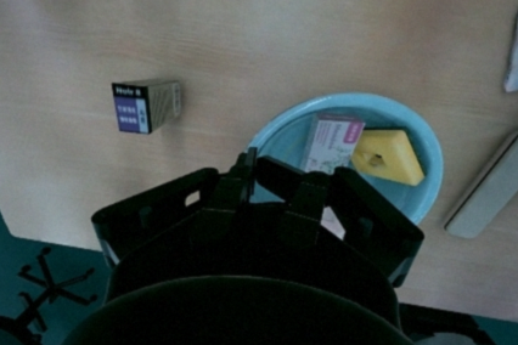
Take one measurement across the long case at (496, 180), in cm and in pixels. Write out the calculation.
True size ≈ 5.4 cm
Endpoints: (483, 168), (513, 195)
Apparent size = sqrt((513 - 483)^2 + (195 - 168)^2) = 40 px
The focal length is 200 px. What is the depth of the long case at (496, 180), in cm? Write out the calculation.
Distance = focal length * true size / apparent size = 200 * 5.4 / 40 = 27.0 cm
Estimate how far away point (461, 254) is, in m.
0.35
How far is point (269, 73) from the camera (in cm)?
26.0
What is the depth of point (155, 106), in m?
0.21
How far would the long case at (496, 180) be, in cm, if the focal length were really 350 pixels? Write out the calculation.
Distance = focal length * true size / apparent size = 350 * 5.4 / 40 = 47.3 cm
